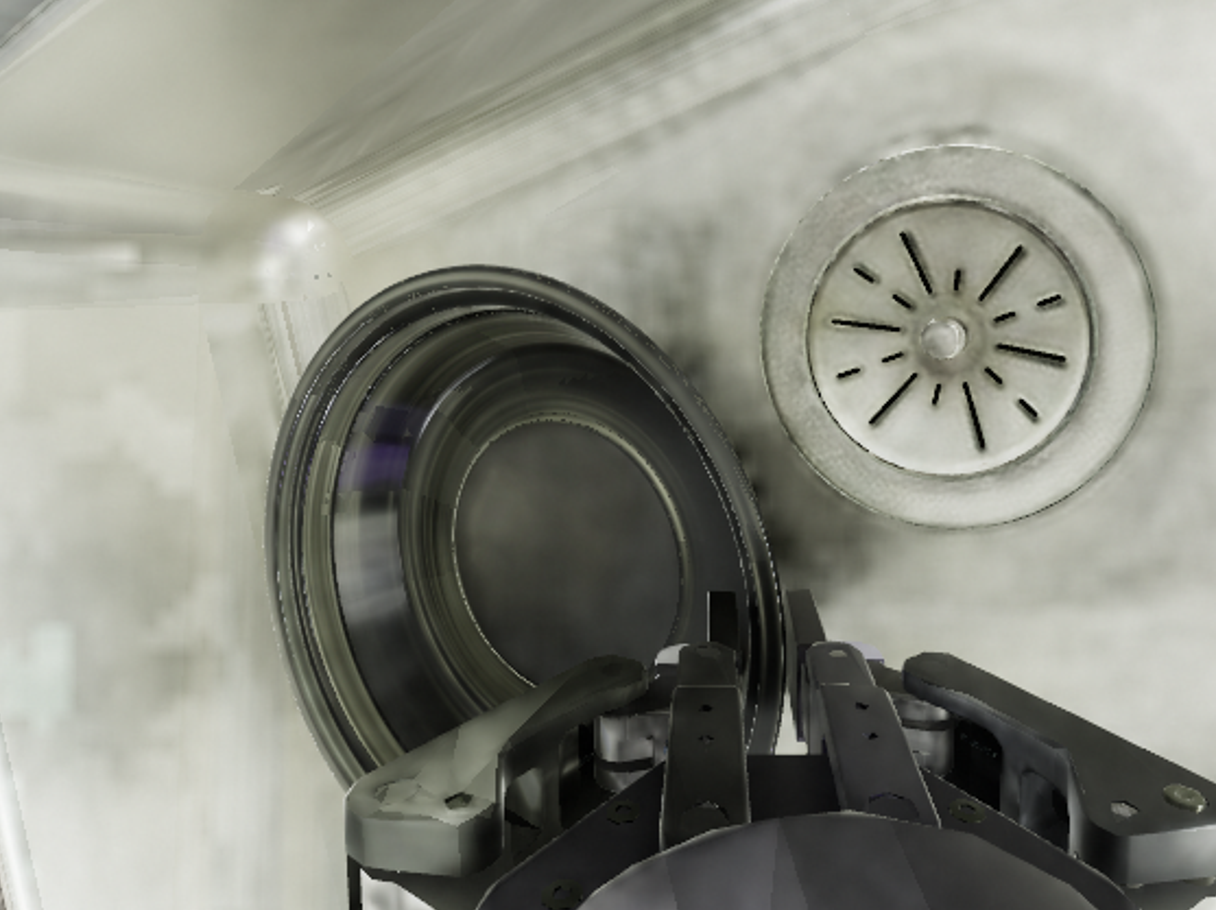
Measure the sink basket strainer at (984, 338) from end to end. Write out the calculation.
True span ≈ 8.5 cm
Edge pixels: (805, 338), (1093, 338)
Span in pixels = 1093 − 805 = 288 px
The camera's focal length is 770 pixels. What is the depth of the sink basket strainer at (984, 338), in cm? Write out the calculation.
Depth = focal length × true span ÷ span in pixels = 770 × 8.5 ÷ 288 = 22.7 cm
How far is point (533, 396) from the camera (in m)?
0.253
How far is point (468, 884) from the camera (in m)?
0.108
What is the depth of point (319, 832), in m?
0.290
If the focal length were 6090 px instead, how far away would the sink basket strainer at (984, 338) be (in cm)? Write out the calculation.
Depth = focal length × true span ÷ span in pixels = 6090 × 8.5 ÷ 288 = 179.7 cm
